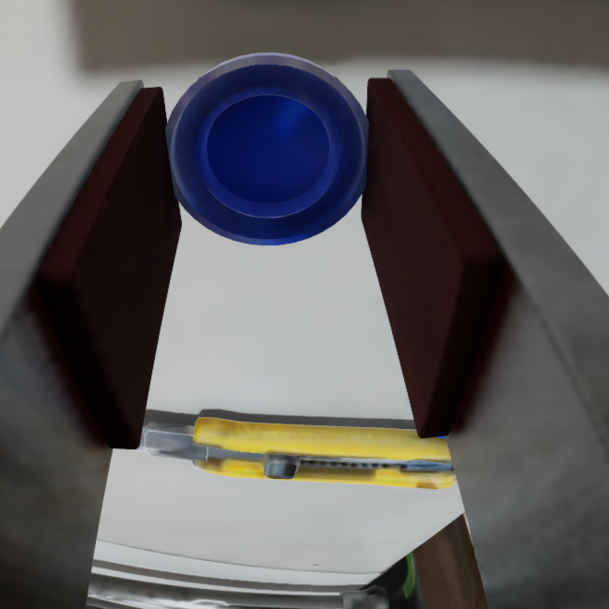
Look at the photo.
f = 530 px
Q1. Can you tell how far the blue plastic cap at (302, 173) is from the camera in inches?
A1. around 3.0 inches

Q2. If I'm looking through this camera, how far away is the yellow utility knife at (241, 443) in inches?
A2. around 8.6 inches

Q3. Depth ordering question: the spot at (35, 459) in front of the spot at (151, 264) relative to the camera? Yes or no?
A3. yes

Q4. Estimate the true distance between the spot at (346, 143) and the blue plastic cap at (302, 173). Give it in inches.
A4. around 0.3 inches

